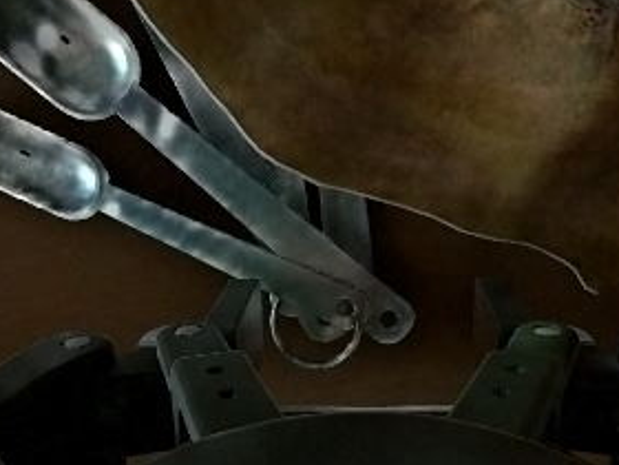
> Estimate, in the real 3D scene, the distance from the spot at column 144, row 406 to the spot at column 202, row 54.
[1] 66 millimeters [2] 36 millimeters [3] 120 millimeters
1
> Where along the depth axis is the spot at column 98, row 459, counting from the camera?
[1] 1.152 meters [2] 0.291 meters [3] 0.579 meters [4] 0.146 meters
4
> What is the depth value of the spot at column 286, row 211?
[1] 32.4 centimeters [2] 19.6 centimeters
2
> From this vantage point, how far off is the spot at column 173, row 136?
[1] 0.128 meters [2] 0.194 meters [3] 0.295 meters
2
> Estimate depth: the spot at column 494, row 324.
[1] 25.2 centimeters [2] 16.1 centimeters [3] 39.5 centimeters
2
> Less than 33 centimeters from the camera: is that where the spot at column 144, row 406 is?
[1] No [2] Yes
2
